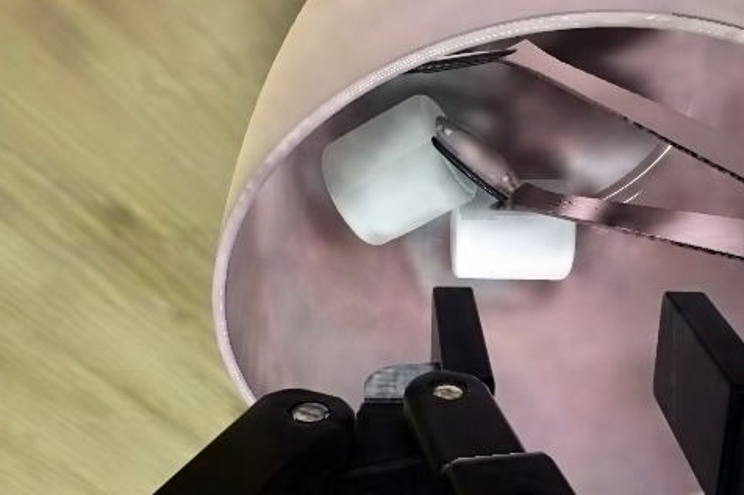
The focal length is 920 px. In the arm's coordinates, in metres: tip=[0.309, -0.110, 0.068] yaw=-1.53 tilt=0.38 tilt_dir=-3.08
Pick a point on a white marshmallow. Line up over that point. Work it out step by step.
White marshmallow: pixel (380, 175)
Spot straight below the gripper: (518, 106)
Error right in the picture ≈ -0.035 m
Error up in the picture ≈ -0.003 m
Picture right, in the arm's axes = (cos(yaw), sin(yaw)) = (cos(-1.53), sin(-1.53)) = (0.041, -0.999)
Picture up, in the arm's axes = (-sin(yaw), cos(yaw)) = (0.999, 0.041)
Move = error right * picture right + error up * picture up = -0.035 * (0.041, -0.999) + (-0.003) * (0.999, 0.041) = (-0.004, 0.035) m
New position = tip + move = (0.309, -0.110) + (-0.004, 0.035) = (0.305, -0.075) m
Length of the move = sqrt((-0.004)^2 + 0.035^2) = 0.035 m
Lined up before moving (within 0.02 m)? 0.035 >= 0.02, so no
